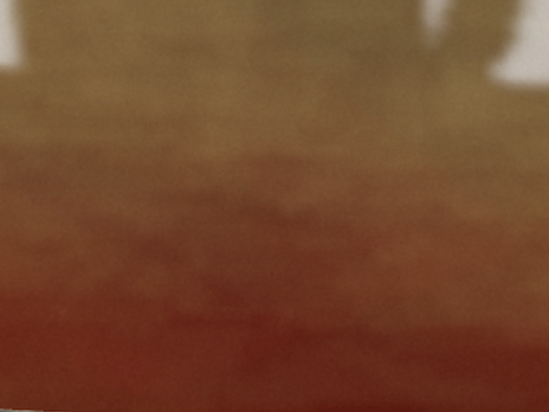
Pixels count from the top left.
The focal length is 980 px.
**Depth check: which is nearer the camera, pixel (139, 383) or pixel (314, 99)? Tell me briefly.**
Of the two, pixel (139, 383) and pixel (314, 99), the one nearest the camera is pixel (314, 99).

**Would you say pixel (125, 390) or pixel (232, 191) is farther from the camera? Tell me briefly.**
Ranking pixel (125, 390) and pixel (232, 191) by depth, the farther comes out as pixel (125, 390).

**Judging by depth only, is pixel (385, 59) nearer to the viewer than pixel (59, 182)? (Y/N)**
Y.

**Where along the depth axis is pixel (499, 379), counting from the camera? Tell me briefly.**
Along the camera's viewing axis, pixel (499, 379) is 18.6 cm out.

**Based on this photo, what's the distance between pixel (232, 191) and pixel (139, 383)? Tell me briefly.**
The estimated distance from pixel (139, 383) to pixel (232, 191) is 7.6 cm.

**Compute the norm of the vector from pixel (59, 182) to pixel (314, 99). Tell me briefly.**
A string stretched from pixel (59, 182) to pixel (314, 99) would measure 4.5 cm.

